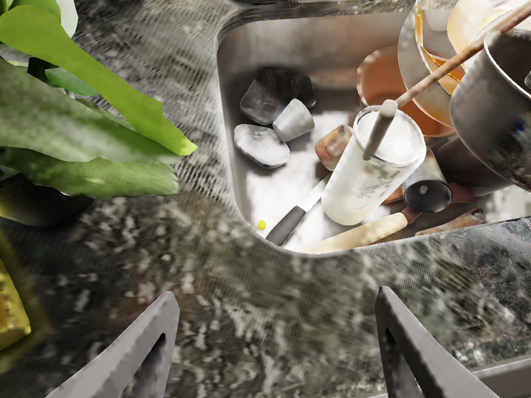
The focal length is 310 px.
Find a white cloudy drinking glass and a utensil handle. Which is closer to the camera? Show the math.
White cloudy drinking glass: at (360, 192), depth ≈ 30.5 cm
Utensil handle: at (387, 109), depth ≈ 19.3 cm
Comparison: 19.3 < 30.5
Closer: utensil handle
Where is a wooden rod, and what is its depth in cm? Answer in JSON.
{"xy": [454, 63], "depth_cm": 32.8}
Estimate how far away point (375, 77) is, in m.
0.46
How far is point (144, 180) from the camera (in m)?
0.18
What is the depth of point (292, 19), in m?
0.40
